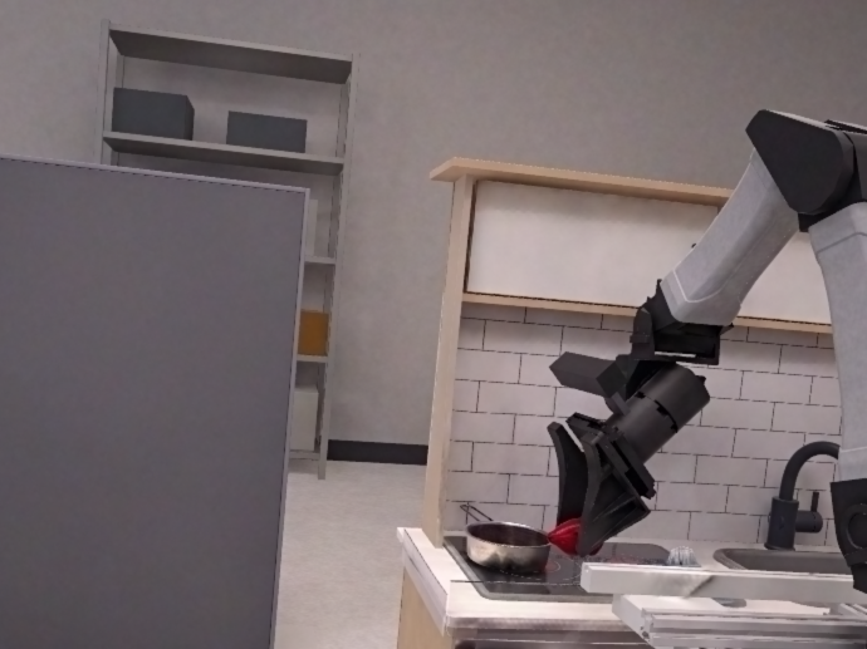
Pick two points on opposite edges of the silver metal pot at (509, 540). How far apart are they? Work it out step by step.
Physical size ≈ 9.2 cm
Edges: (464, 531), (547, 559)
Apparent size = √((547 - 464)² + (559 - 531)²) = 88 px
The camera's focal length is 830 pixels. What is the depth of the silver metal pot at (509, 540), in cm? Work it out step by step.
Distance from the camera = focal length × physical size / apparent size = 830 × 9.2 / 88 = 86.8 cm
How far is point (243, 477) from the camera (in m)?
1.679
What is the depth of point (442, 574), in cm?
86.2
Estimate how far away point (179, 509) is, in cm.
165.6
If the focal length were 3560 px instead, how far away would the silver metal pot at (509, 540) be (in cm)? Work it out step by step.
Distance from the camera = focal length × physical size / apparent size = 3560 × 9.2 / 88 = 372.2 cm
